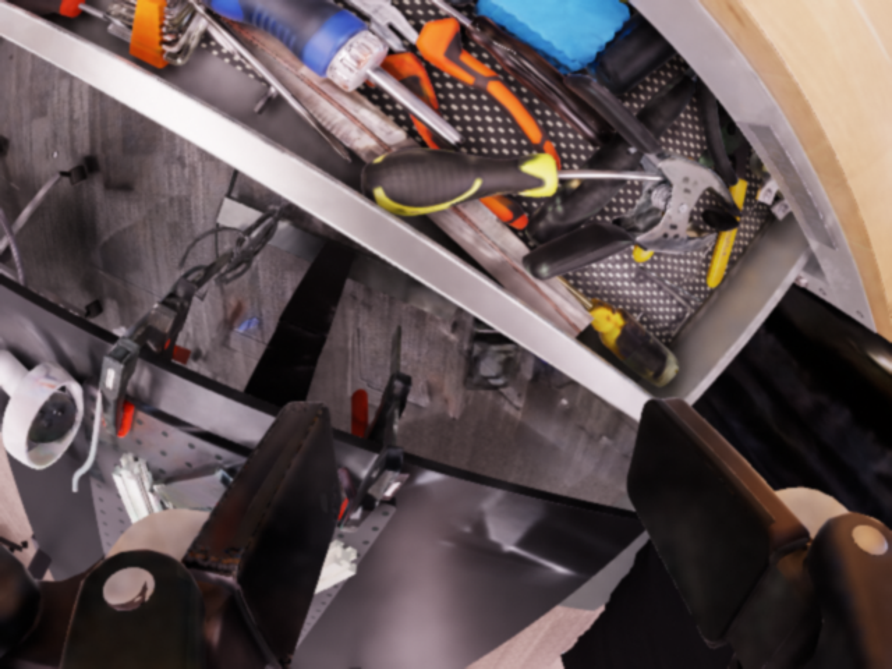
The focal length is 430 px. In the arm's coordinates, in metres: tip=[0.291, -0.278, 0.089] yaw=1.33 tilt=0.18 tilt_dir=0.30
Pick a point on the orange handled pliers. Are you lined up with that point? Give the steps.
Orange handled pliers: at (436, 50)
Going straight down, the gripper lands at: (429, 216)
Error right in the image: about 0.004 m
Error up in the image: about 0.090 m
Image right, in the arm's axes = (cos(yaw), sin(yaw)) = (cos(1.33), sin(1.33)) = (0.238, 0.971)
Image up, in the arm's axes = (-sin(yaw), cos(yaw)) = (-0.971, 0.238)
Move = error right * image right + error up * image up = 0.004 * (0.238, 0.971) + 0.090 * (-0.971, 0.238) = (-0.086, 0.025) m
Goal = tip + move = (0.291, -0.278) + (-0.086, 0.025) = (0.205, -0.253) m
Length of the move = sqrt((-0.086)^2 + 0.025^2) = 0.090 m
Lined up (within 0.02 m)? 0.090 >= 0.02, so no
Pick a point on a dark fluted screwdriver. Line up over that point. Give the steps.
Dark fluted screwdriver: at (600, 128)
Going straight down, the gripper lands at: (429, 216)
Error right in the image: about 0.088 m
Error up in the image: about 0.054 m
Image right, in the arm's axes = (cos(yaw), sin(yaw)) = (cos(1.33), sin(1.33)) = (0.238, 0.971)
Image up, in the arm's axes = (-sin(yaw), cos(yaw)) = (-0.971, 0.238)
Move = error right * image right + error up * image up = 0.088 * (0.238, 0.971) + 0.054 * (-0.971, 0.238) = (-0.031, 0.098) m
Goal = tip + move = (0.291, -0.278) + (-0.031, 0.098) = (0.260, -0.180) m
Length of the move = sqrt((-0.031)^2 + 0.098^2) = 0.103 m
Lined up already (within 0.02 m)? 0.103 >= 0.02, so no
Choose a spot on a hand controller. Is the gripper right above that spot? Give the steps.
Hand controller: at (28, 407)
Going straight down, the gripper lands at: (429, 216)
Error right in the image: about -0.304 m
Error up in the image: about -0.092 m
Image right, in the arm's axes = (cos(yaw), sin(yaw)) = (cos(1.33), sin(1.33)) = (0.238, 0.971)
Image up, in the arm's axes = (-sin(yaw), cos(yaw)) = (-0.971, 0.238)
Move = error right * image right + error up * image up = -0.304 * (0.238, 0.971) + (-0.092) * (-0.971, 0.238) = (0.017, -0.317) m
Goal = tip + move = (0.291, -0.278) + (0.017, -0.317) = (0.308, -0.595) m
Length of the move = sqrt(0.017^2 + (-0.317)^2) = 0.317 m
Lined up (within 0.02 m)? 0.317 >= 0.02, so no
